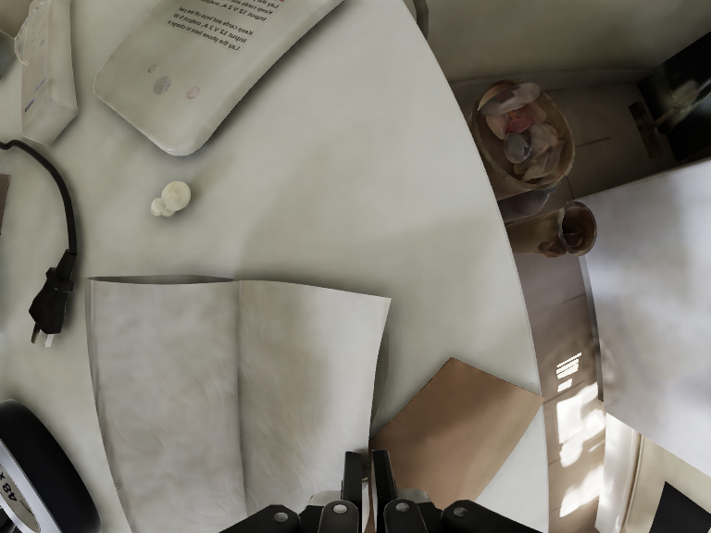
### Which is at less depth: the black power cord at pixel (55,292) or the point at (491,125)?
black power cord at pixel (55,292)

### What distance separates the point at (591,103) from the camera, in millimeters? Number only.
871

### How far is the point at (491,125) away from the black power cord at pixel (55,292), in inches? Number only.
23.3

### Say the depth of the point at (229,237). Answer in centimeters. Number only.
14.2

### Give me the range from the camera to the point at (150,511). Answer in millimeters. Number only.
89

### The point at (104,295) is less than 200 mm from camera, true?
Yes.

